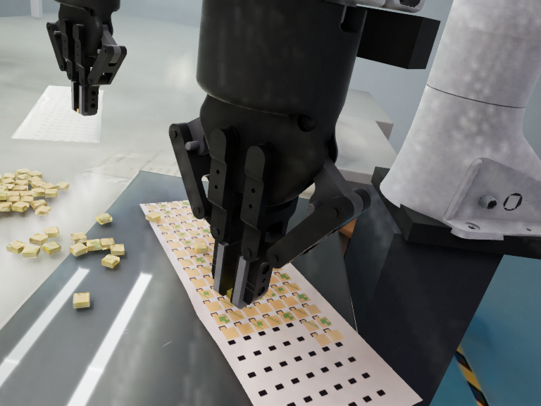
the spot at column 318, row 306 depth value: 0.335 m
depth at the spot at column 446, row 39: 0.457 m
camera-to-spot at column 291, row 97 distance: 0.176 m
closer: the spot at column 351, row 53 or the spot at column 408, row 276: the spot at column 351, row 53
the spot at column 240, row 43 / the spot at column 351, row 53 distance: 0.050 m
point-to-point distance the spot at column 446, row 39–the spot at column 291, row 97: 0.362 m
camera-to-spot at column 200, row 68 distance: 0.190 m
